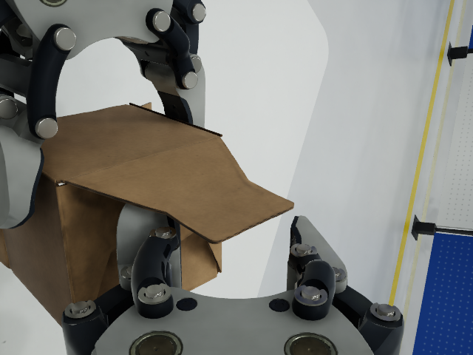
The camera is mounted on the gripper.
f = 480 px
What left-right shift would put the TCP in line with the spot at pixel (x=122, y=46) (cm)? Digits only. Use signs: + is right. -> -10.5
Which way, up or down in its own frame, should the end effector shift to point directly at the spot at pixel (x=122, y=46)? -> up
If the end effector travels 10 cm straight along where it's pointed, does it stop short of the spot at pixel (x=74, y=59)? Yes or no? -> Yes
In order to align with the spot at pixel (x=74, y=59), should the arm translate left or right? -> left
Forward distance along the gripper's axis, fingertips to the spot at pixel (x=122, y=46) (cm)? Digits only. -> 26.8
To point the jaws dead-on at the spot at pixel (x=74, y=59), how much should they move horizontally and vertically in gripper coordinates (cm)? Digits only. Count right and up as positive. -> (-13.6, 3.8)
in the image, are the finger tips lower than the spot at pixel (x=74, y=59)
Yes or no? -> Yes
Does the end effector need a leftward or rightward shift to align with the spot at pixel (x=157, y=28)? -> left
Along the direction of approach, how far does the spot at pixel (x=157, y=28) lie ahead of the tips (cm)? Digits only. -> 1.4
